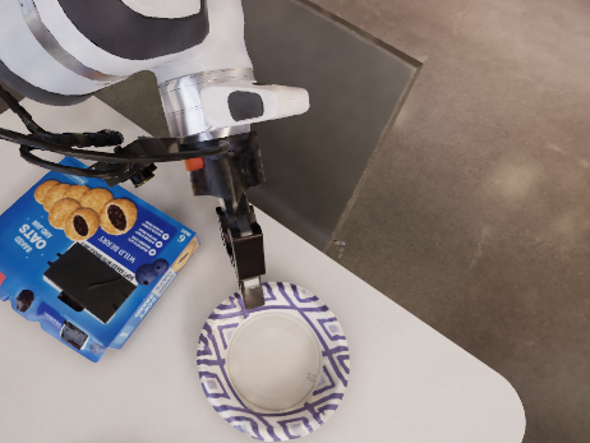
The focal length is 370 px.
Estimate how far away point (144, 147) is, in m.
0.274
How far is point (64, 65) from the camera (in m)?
0.259
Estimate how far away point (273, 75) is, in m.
0.651
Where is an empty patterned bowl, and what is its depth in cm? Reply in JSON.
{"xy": [252, 363], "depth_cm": 39.9}
